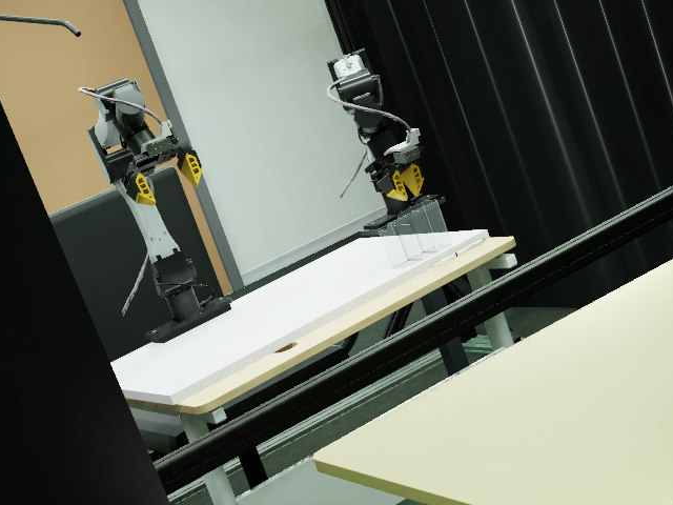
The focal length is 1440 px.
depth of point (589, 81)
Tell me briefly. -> I'd say 396 centimeters.
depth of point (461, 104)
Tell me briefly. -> I'd say 462 centimeters.
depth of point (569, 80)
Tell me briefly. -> I'd say 409 centimeters.
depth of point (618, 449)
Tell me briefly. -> I'd say 146 centimeters.
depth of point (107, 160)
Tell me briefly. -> I'd say 311 centimeters.
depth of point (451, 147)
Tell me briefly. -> I'd say 477 centimeters.
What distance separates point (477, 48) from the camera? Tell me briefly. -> Approximately 448 centimeters.
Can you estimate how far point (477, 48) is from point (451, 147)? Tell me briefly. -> Best guess: 41 centimeters.
